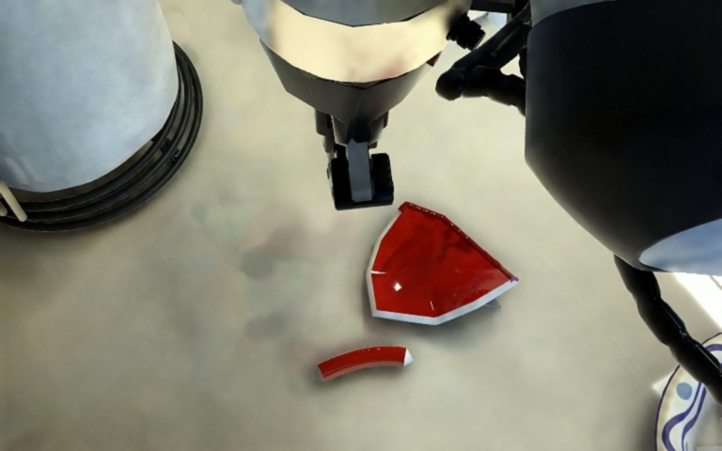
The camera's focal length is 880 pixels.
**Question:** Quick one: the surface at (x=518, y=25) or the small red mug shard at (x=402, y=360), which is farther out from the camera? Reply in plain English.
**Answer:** Of the small red mug shard at (x=402, y=360) and the surface at (x=518, y=25), the camera is farther from the small red mug shard at (x=402, y=360).

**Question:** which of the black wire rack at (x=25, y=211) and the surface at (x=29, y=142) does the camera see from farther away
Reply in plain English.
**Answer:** Given the black wire rack at (x=25, y=211) and the surface at (x=29, y=142), the farther one from the lens is the black wire rack at (x=25, y=211).

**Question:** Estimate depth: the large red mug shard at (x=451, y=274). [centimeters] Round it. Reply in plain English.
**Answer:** The large red mug shard at (x=451, y=274) has a depth from the camera of 52 centimeters.

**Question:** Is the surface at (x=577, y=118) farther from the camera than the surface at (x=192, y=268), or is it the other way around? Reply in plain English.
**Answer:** Of the surface at (x=577, y=118) and the surface at (x=192, y=268), the one sitting further away is the surface at (x=192, y=268).

